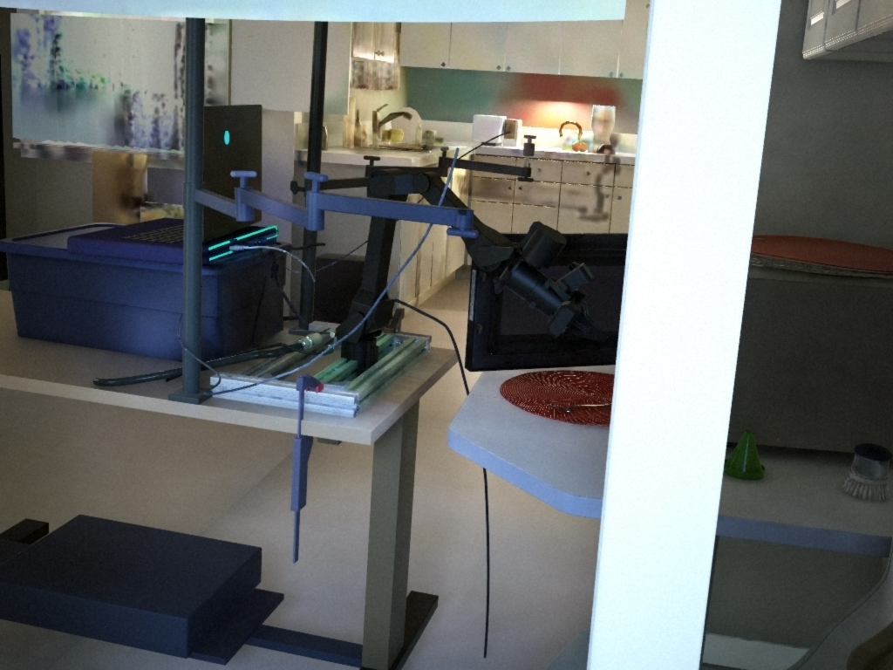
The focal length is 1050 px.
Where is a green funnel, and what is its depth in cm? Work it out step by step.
Location: (746, 447)
Endpoints: (743, 479), (749, 430)
Size in the image = sqrt((749 - 743)^2 + (479 - 430)^2) = 49 px
Real size: about 7.8 cm
Depth = focal length * real size / size in the image = 1050 * 7.8 / 49 = 167.1 cm
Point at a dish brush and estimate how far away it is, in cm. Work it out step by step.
Location: (875, 460)
Endpoints: (865, 498), (869, 443)
Size in the image = sqrt((869 - 865)^2 + (498 - 443)^2) = 55 px
Real size: about 8.7 cm
Depth = focal length * real size / size in the image = 1050 * 8.7 / 55 = 166.1 cm
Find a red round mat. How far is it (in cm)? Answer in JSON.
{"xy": [800, 248], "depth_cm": 202.9}
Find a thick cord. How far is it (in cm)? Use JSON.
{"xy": [122, 380], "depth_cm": 187.8}
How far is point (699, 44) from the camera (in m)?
0.804
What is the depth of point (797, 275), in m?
1.769
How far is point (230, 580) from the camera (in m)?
2.282
